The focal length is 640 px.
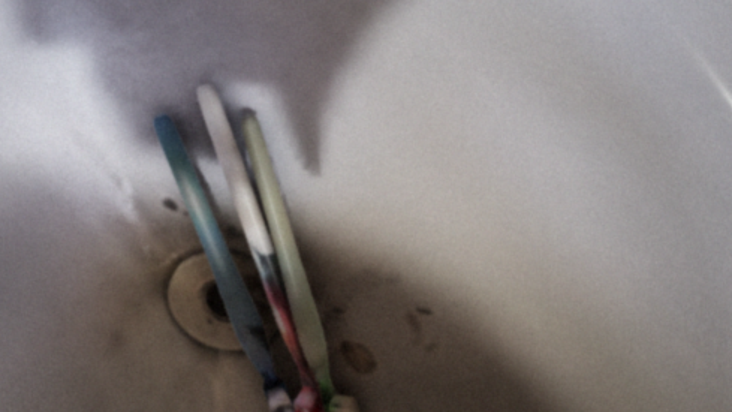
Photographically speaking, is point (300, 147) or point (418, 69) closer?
point (418, 69)

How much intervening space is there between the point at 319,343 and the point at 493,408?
88 mm

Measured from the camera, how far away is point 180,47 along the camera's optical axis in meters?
0.233

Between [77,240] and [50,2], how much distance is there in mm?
111

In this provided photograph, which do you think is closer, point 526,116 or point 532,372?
point 526,116

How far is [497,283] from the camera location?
0.269 meters

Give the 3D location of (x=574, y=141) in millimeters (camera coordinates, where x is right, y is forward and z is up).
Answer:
(59, 186, 18)

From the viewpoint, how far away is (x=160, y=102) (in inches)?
10.01

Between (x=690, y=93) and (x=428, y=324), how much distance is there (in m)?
0.189

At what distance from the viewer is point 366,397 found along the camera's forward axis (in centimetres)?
32.8

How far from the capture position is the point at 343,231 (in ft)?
0.947

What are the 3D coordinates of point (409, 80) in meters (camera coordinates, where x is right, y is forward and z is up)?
(0.014, 0.219, 0.042)

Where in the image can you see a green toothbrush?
(307, 316)

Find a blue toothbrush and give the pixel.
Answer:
(202, 217)

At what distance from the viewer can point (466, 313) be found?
286 mm

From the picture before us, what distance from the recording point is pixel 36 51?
9.03 inches

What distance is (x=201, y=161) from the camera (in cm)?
27.6

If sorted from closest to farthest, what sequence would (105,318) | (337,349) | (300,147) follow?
(300,147) < (105,318) < (337,349)

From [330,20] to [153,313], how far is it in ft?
0.612
